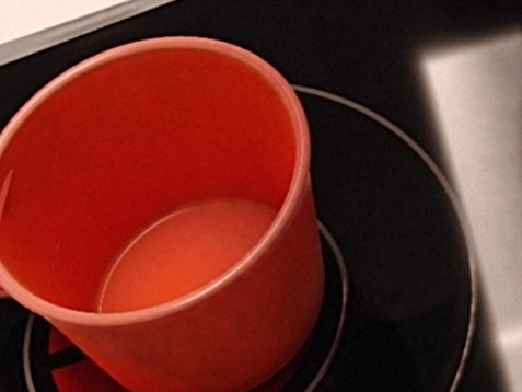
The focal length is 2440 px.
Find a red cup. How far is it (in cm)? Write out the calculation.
Position in the image: (78, 199)
Endpoints: (8, 122), (323, 293)
Apparent span = √((323 − 8)² + (293 − 122)²) = 358 px
True span ≈ 6.2 cm
Depth = focal length × true span ÷ apparent span = 2440 × 6.2 ÷ 358 = 42.3 cm
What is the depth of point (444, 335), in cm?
41.6
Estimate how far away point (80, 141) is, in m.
0.434
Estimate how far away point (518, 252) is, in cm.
42.1
